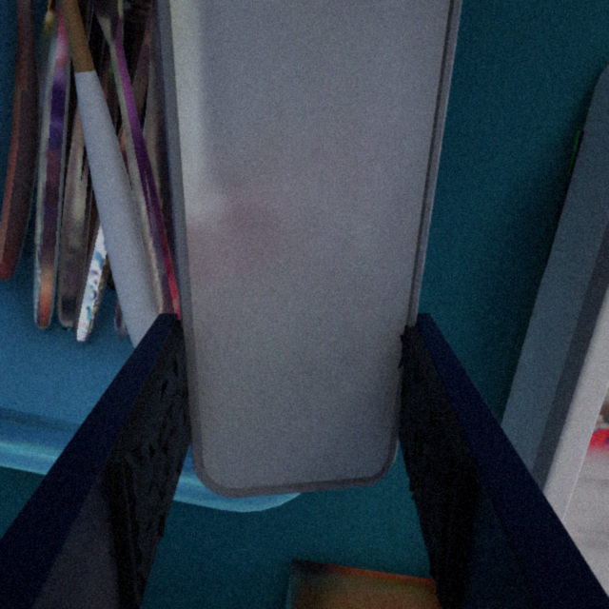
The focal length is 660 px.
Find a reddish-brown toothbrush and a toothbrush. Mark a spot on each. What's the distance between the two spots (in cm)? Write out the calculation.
Reddish-brown toothbrush: at (16, 235), depth: about 25.8 cm
Toothbrush: at (45, 230), depth: about 25.7 cm
Offset across the image: about 1.1 cm
Depth offset = 25.8 - 25.7 = 0.1 cm
Distance = sqrt(offset across the image^2 + depth offset^2) = sqrt(1.1^2 + 0.1^2) = 1.1 cm
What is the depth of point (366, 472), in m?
0.140
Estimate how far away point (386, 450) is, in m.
0.139
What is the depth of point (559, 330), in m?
0.281
